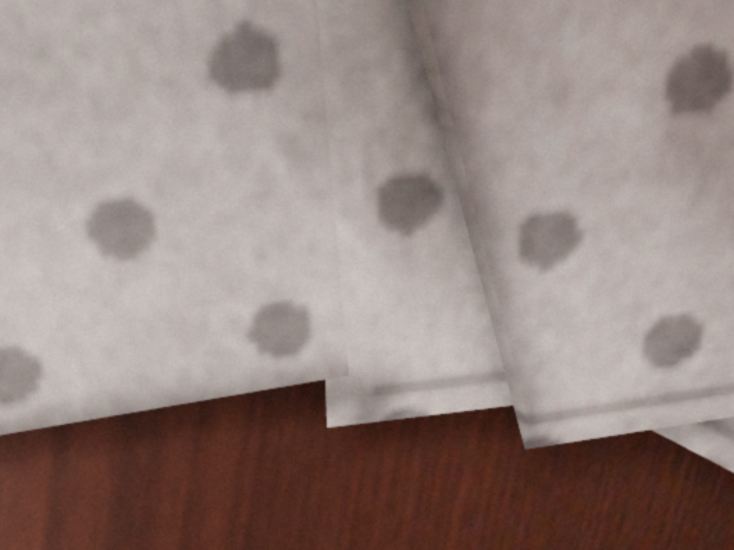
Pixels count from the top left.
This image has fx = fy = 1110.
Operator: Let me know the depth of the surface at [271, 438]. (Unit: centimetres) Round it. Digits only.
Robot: 17
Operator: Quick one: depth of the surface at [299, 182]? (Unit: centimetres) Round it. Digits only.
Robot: 14
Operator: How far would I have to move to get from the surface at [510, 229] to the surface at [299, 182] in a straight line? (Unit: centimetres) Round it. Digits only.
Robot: 3
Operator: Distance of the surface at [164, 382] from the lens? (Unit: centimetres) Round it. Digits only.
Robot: 15
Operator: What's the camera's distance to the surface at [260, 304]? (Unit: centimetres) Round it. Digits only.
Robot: 14
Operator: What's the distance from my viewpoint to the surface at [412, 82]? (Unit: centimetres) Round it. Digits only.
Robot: 13
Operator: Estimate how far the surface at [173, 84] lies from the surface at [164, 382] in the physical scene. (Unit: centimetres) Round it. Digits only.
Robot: 4
